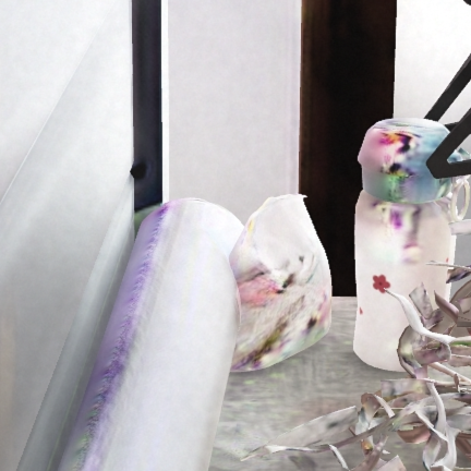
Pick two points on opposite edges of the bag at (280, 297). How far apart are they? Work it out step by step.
True size ≈ 12.5 cm
Endpoints: (279, 196), (281, 360)
Apparent size = sqrt((281 - 279)^2 + (360 - 196)^2) = 164 px
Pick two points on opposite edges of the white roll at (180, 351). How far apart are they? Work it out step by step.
True size ≈ 8.9 cm
Endpoints: (106, 326), (229, 368)
Apparent size = sqrt((229 - 106)^2 + (368 - 326)^2) = 130 px
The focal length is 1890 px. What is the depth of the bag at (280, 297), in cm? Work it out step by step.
Depth = focal length * true size / apparent size = 1890 * 12.5 / 164 = 144.1 cm
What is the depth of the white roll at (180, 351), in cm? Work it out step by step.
Depth = focal length * true size / apparent size = 1890 * 8.9 / 130 = 129.4 cm
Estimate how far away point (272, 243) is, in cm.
141.7
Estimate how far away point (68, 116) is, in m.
1.142
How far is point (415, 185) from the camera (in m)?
1.380
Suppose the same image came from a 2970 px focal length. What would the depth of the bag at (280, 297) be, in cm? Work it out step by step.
Depth = focal length * true size / apparent size = 2970 * 12.5 / 164 = 226.4 cm
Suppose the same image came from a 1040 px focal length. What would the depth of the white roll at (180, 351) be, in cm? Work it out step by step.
Depth = focal length * true size / apparent size = 1040 * 8.9 / 130 = 71.2 cm
